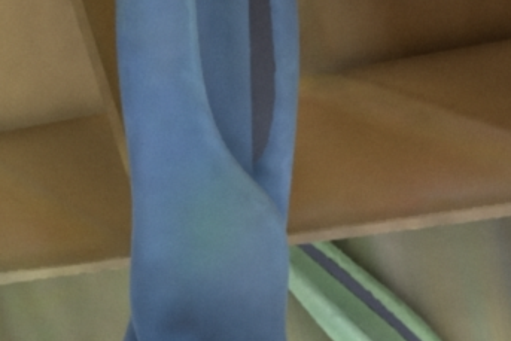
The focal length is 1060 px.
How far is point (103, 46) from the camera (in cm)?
16.5
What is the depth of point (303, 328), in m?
0.265
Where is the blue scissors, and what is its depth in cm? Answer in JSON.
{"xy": [224, 81], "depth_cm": 11.0}
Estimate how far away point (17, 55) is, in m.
0.256
